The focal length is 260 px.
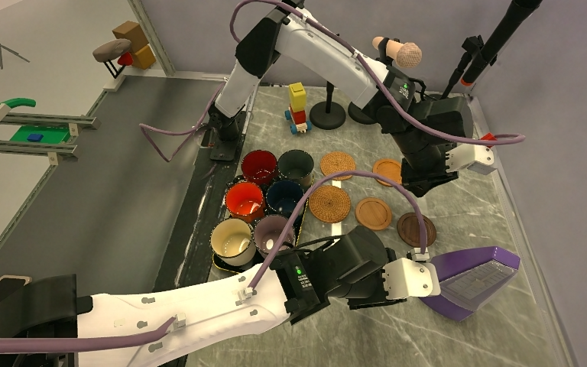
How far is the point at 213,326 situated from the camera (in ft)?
0.73

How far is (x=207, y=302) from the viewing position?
0.755 feet

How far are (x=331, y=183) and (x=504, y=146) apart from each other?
50.7 cm

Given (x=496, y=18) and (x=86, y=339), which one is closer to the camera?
(x=86, y=339)

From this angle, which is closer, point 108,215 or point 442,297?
point 442,297

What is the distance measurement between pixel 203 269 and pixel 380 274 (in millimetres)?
401

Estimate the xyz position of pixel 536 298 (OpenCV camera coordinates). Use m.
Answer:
(0.526, 0.249, 0.564)

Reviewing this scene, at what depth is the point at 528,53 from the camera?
684 millimetres

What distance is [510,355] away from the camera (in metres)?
0.50

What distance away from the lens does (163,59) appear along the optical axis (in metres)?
0.91

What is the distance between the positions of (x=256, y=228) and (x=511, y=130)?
2.432 feet

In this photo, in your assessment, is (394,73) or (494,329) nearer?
(394,73)

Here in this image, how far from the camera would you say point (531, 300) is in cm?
55.0

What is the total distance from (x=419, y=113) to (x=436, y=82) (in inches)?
23.92

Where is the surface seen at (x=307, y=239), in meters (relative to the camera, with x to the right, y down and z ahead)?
(0.035, 0.137, 0.635)

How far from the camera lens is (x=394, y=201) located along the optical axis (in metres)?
0.68

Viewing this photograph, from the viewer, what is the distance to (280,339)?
529 mm
